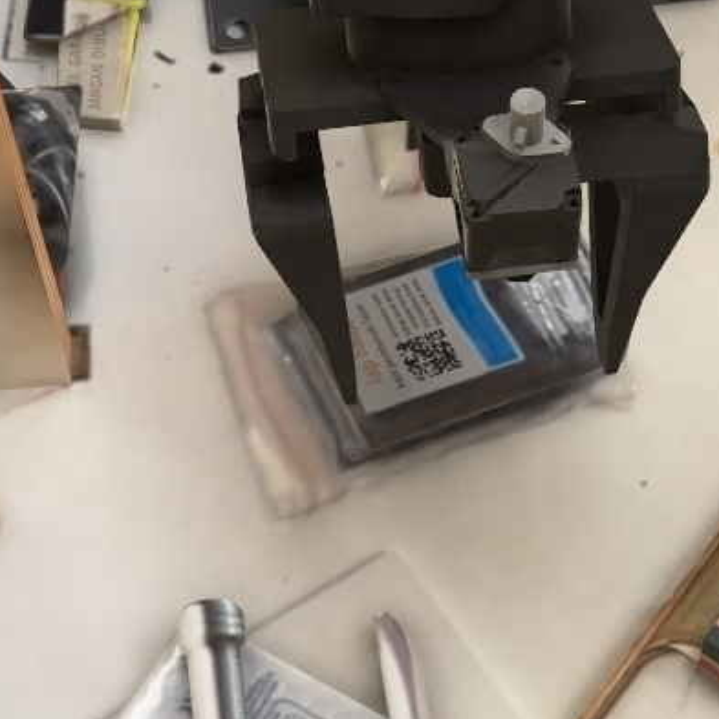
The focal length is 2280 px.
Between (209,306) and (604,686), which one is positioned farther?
(209,306)

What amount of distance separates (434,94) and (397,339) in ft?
0.770

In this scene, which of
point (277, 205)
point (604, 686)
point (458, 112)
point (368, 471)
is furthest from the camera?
point (368, 471)

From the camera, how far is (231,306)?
2.617ft

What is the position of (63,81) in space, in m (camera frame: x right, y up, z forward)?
(-0.109, 0.102, 0.841)

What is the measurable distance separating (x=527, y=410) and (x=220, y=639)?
13.9cm

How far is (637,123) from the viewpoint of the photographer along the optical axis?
0.563m

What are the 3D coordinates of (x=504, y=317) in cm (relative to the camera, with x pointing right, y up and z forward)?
(4.9, 1.4, 77.5)

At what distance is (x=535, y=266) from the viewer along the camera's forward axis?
1.649ft

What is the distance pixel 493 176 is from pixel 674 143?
0.090m

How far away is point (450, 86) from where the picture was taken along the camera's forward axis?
547mm

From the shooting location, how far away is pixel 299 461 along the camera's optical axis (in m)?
0.766

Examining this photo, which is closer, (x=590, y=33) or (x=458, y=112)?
(x=458, y=112)

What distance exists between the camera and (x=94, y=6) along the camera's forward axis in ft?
2.796

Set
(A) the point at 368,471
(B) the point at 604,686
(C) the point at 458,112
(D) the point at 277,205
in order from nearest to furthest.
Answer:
1. (C) the point at 458,112
2. (D) the point at 277,205
3. (B) the point at 604,686
4. (A) the point at 368,471

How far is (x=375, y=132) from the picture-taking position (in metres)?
0.833

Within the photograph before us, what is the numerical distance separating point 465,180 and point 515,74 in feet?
0.225

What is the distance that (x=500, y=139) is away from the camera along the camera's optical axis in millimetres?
493

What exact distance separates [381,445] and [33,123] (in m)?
0.161

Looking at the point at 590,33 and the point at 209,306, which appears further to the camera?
the point at 209,306

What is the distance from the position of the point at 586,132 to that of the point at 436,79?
41 millimetres

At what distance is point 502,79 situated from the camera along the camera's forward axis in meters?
0.548

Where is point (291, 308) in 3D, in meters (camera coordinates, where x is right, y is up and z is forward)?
(-0.024, 0.018, 0.792)
